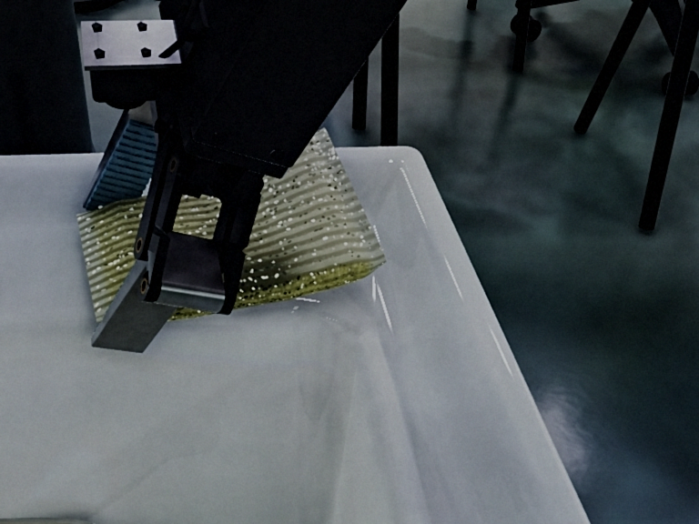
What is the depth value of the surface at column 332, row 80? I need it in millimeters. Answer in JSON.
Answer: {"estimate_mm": 278}
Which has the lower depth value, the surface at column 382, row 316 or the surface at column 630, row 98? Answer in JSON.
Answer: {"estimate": "surface at column 382, row 316"}
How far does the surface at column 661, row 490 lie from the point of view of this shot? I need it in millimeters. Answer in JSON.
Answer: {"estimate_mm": 917}
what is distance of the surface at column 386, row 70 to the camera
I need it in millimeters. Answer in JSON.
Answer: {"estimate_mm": 1206}
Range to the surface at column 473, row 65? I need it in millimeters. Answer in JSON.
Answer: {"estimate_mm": 1796}
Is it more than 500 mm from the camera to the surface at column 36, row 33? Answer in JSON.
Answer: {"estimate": true}
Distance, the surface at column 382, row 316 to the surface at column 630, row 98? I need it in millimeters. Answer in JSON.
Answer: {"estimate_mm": 1493}
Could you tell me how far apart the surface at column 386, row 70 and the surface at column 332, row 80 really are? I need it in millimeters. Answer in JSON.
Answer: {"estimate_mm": 955}
